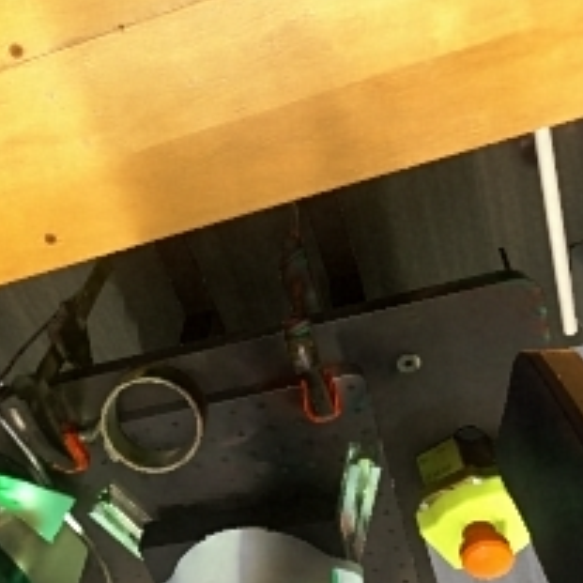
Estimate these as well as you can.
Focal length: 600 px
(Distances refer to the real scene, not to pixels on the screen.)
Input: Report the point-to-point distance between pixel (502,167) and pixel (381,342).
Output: 954 mm
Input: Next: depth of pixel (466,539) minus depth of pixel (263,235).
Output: -883 mm
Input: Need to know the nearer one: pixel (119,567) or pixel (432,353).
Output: pixel (432,353)
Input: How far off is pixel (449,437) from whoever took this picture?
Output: 550 mm
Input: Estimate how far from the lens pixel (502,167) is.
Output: 1305 mm
